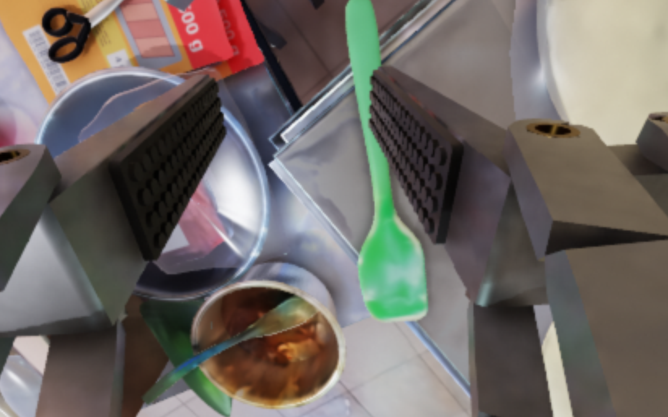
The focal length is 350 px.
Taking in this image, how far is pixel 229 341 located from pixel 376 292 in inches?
10.46

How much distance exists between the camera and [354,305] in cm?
50.6

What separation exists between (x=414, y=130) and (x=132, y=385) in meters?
0.52

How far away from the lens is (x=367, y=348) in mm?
1206

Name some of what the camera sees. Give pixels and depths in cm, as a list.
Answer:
- scissors [111,2]: 36.5 cm
- blue green spatula [278,322]: 47.2 cm

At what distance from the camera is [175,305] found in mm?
464

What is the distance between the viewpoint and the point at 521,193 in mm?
37

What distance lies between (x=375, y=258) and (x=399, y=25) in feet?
0.58

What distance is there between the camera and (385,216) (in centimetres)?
26.1

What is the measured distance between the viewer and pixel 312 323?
496 mm

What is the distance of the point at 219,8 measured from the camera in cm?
38.0

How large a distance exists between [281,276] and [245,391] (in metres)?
0.18

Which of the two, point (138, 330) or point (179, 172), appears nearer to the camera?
point (179, 172)

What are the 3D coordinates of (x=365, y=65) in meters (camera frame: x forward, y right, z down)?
(0.230, 0.020, -0.092)

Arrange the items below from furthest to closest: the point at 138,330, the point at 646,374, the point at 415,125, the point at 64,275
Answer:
1. the point at 138,330
2. the point at 415,125
3. the point at 64,275
4. the point at 646,374

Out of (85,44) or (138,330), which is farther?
(138,330)

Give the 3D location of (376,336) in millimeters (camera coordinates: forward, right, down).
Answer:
(1188, 146, 445)

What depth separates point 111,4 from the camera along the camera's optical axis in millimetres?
366
